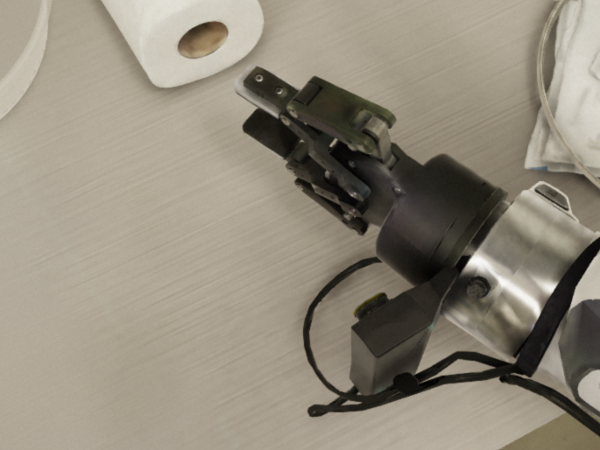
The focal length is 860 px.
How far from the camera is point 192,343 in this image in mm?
615

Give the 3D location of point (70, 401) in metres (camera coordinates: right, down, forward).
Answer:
(-0.160, 0.123, 0.601)

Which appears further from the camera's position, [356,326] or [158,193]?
[158,193]

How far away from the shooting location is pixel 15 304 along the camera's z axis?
626 millimetres

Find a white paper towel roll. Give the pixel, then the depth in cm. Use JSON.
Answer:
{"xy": [205, 2], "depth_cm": 60.5}

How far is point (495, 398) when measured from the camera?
59.9cm

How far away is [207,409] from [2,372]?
14.9 cm

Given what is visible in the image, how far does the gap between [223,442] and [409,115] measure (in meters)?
0.29

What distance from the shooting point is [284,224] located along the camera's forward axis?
0.65m

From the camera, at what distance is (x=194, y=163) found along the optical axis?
2.181 ft

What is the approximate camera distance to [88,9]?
2.351 feet

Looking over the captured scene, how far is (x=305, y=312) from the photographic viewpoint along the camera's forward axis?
0.62 metres

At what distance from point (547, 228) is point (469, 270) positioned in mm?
47

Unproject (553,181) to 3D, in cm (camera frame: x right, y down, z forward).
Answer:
(19.2, -3.3, 65.6)

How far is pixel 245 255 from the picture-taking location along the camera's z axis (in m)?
0.64

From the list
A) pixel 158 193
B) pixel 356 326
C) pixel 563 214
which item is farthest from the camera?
pixel 158 193

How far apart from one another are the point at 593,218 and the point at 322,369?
23.1cm

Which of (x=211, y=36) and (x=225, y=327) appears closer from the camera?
(x=225, y=327)
